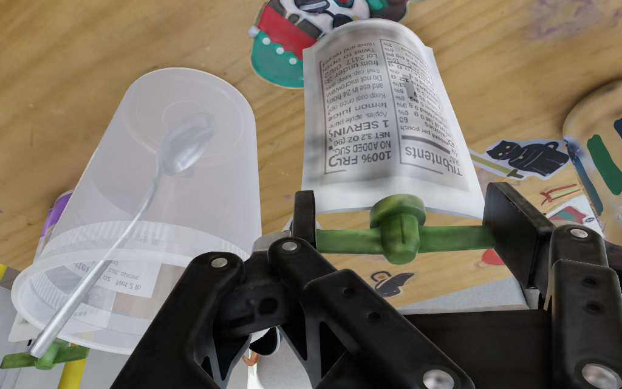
Which of the pouch located at (362, 73) and point (559, 8) is the camera farther from?
=> point (559, 8)
Please determine how far apart the silver spoon located at (44, 343) and the pouch located at (362, 73) are. Report lengths in m.
=> 0.197
Need the closer of point (590, 254) and the silver spoon located at (44, 343) to the camera.
=> point (590, 254)
Between point (569, 318) and point (481, 85), which is nearer the lens?
=> point (569, 318)
which one is more distant point (276, 310) or point (300, 59)
=> point (300, 59)
What's the depth to point (363, 73) in m?
=> 0.191
